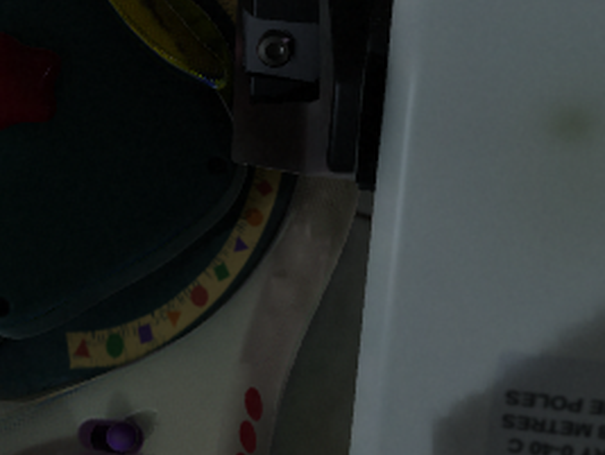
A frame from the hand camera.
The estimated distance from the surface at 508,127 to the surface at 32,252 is 21.5cm.
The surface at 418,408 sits 12.1cm from the camera.
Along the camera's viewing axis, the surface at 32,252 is 30.2cm out.
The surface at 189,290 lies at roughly 34.8cm from the camera.
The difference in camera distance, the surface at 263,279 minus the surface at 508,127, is 24.9cm.
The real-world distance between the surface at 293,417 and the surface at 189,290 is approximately 9.8cm.
